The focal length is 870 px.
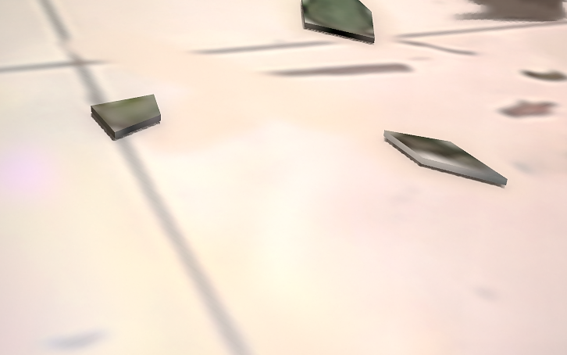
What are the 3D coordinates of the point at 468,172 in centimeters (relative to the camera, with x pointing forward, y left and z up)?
(23.2, -4.9, 0.1)

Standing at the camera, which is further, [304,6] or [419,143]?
[304,6]

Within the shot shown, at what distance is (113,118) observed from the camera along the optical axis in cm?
24.6

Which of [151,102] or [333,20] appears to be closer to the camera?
[151,102]

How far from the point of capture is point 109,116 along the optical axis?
0.247 m

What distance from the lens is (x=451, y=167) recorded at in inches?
9.21

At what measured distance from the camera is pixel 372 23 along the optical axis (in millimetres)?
334

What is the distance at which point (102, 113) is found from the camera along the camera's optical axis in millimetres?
248

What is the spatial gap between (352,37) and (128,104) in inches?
4.07

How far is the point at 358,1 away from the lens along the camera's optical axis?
357 millimetres

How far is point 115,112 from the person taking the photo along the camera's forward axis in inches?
9.82

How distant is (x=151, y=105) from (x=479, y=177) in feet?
0.315

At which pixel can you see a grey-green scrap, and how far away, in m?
[116,116], 0.247 m

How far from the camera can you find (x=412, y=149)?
240 mm

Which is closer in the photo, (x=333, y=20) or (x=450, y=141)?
(x=450, y=141)

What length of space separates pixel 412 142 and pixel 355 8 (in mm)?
119

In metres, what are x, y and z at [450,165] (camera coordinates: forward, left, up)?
(0.234, -0.045, 0.003)
